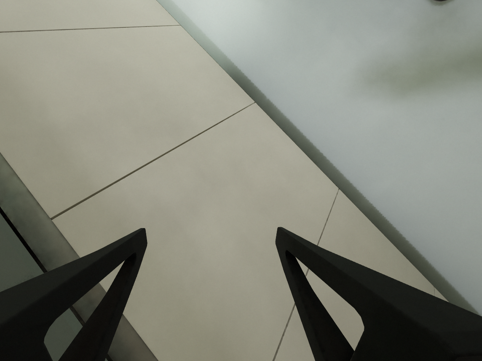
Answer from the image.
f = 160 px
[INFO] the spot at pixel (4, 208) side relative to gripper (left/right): left
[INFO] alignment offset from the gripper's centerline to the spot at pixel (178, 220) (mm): 82 to the left; 150 down
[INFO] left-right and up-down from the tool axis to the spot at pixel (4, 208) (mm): 362 to the left; 73 down
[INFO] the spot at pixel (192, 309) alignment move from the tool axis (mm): 44 to the left; 280 down
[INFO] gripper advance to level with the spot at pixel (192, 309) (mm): 122
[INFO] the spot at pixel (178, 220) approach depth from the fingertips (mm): 225
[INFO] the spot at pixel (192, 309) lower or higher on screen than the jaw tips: lower
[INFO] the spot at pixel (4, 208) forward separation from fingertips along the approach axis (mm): 164
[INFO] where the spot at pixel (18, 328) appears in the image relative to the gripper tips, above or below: below
